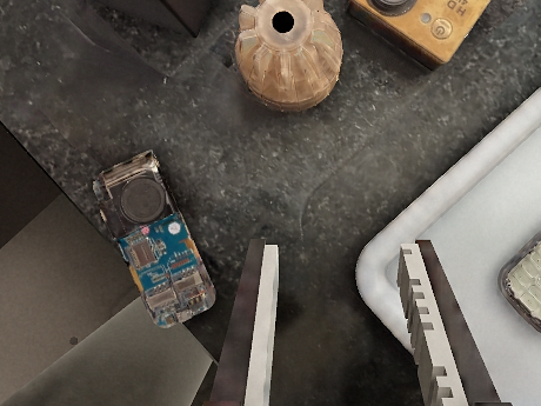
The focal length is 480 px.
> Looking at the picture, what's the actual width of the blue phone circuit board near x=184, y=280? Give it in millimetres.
38
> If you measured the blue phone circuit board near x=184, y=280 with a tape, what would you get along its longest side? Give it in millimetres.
91
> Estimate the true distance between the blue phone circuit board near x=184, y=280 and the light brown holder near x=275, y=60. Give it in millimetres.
132
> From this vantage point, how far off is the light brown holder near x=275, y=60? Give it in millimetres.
204
